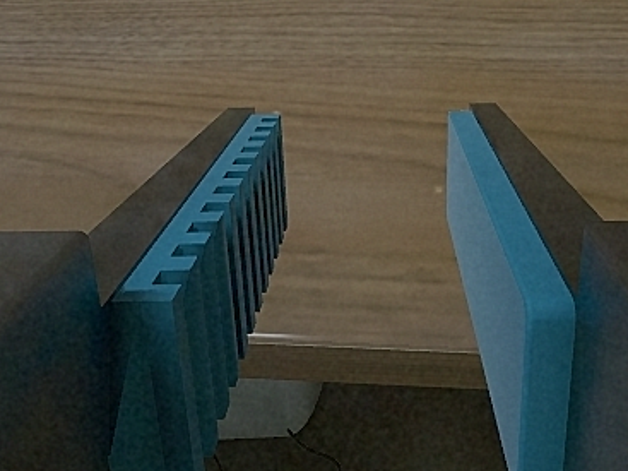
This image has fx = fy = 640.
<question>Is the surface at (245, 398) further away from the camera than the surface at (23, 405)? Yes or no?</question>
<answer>Yes</answer>
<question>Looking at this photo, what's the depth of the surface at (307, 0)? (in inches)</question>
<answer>10.3</answer>
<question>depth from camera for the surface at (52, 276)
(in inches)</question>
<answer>1.4</answer>
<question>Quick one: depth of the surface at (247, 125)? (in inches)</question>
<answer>3.1</answer>
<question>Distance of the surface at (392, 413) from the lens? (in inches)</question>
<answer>41.3</answer>
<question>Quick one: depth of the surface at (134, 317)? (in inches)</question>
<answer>1.7</answer>
